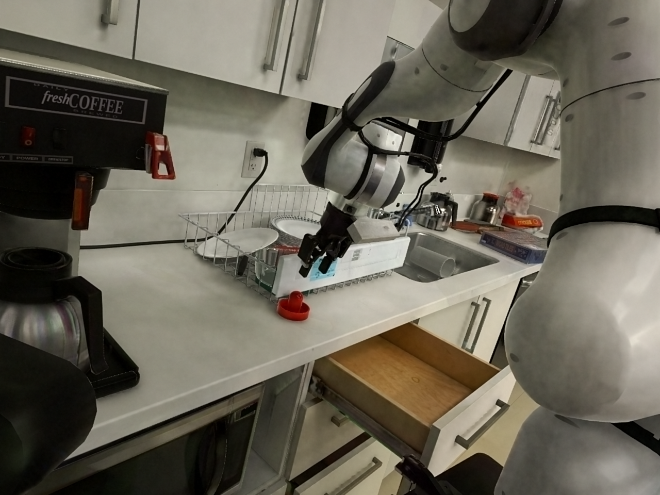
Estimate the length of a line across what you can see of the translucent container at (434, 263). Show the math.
Physical size ≈ 21.3 cm
Endpoints: (409, 254), (453, 270)
Size in the image = sqrt((453 - 409)^2 + (270 - 254)^2) = 47 px
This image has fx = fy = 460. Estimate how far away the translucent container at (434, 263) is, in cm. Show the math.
Depth = focal length * physical size / size in the image = 460 * 21.3 / 47 = 208.5 cm
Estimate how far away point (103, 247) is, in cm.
117.3
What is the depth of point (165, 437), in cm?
79.3
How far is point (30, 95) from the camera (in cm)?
49.0
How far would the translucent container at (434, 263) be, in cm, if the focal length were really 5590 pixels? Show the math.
Depth = focal length * physical size / size in the image = 5590 * 21.3 / 47 = 2533.3 cm
